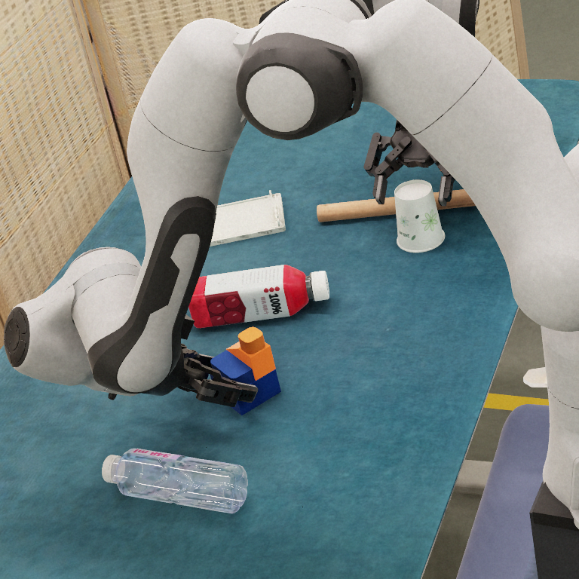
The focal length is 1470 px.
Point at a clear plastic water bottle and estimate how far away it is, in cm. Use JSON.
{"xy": [150, 481], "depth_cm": 174.8}
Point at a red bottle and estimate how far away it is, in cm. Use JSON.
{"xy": [271, 295], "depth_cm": 201.3}
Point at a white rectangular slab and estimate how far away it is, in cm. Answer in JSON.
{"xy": [240, 214], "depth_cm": 226.8}
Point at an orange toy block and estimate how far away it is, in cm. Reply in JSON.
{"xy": [248, 348], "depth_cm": 185.3}
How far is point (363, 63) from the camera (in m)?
1.396
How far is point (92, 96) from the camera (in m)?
2.797
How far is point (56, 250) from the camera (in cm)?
274.6
